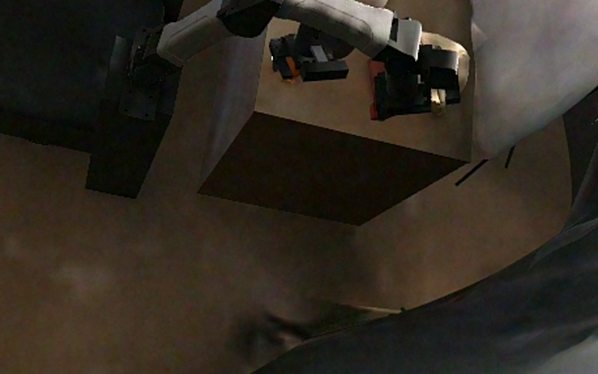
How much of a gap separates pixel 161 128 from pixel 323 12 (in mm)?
547

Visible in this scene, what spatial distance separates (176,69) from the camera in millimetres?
1286

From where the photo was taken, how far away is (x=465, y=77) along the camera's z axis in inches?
61.41

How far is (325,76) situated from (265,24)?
28.3cm

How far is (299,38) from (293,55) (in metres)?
0.04

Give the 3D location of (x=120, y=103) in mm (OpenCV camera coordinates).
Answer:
(-345, -160, 1353)

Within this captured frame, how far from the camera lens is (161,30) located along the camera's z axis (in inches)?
49.93

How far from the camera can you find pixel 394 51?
1.09 metres

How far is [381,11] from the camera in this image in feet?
3.58

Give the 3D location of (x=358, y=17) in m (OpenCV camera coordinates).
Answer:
(0.091, -0.260, 1.069)

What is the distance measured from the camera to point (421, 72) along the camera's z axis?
1147mm

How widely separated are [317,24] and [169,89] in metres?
0.45

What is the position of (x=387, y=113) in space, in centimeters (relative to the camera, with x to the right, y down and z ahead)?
(16.1, -13.5, 127.6)

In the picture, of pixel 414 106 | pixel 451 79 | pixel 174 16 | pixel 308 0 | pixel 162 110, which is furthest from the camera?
pixel 174 16

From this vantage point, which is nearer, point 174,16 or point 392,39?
point 392,39

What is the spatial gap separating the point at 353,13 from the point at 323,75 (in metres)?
0.27

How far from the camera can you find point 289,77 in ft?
4.51

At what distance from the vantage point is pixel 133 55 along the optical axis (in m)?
1.33

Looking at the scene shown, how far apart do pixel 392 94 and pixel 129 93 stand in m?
0.51

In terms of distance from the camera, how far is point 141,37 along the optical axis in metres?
1.41

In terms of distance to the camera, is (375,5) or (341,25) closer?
(341,25)

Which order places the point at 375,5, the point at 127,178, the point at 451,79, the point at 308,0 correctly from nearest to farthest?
the point at 308,0
the point at 451,79
the point at 375,5
the point at 127,178

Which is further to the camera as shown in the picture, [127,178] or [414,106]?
[127,178]
